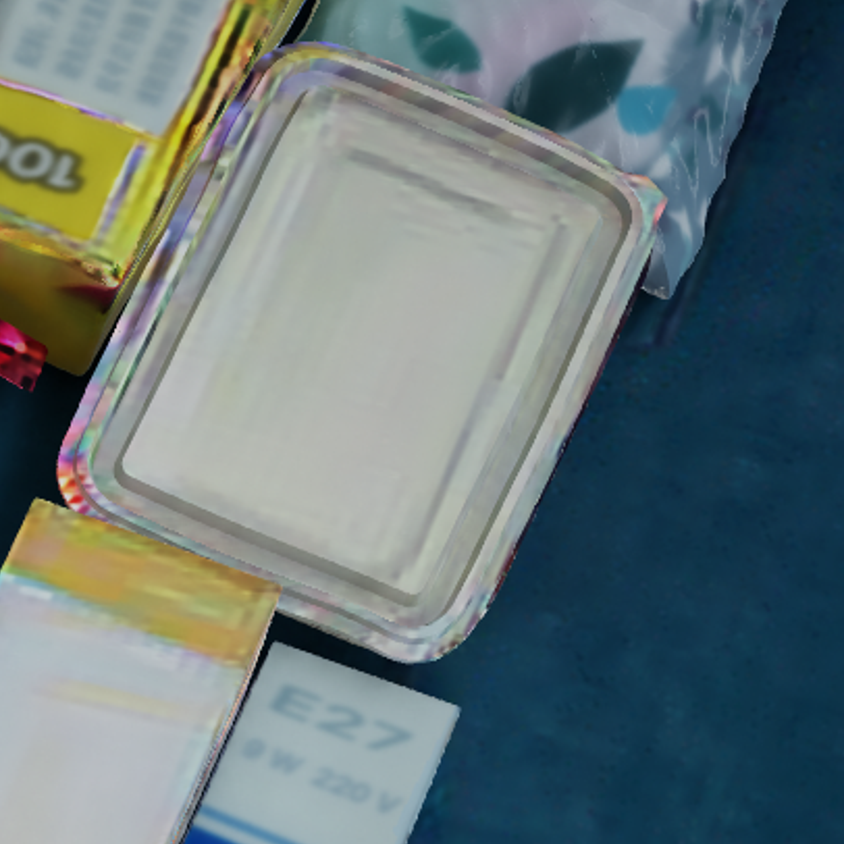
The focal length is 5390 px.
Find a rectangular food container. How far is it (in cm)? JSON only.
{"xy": [416, 233], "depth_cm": 151.4}
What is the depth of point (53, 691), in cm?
142.4
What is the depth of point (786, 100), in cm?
161.3
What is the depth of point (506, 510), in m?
1.477
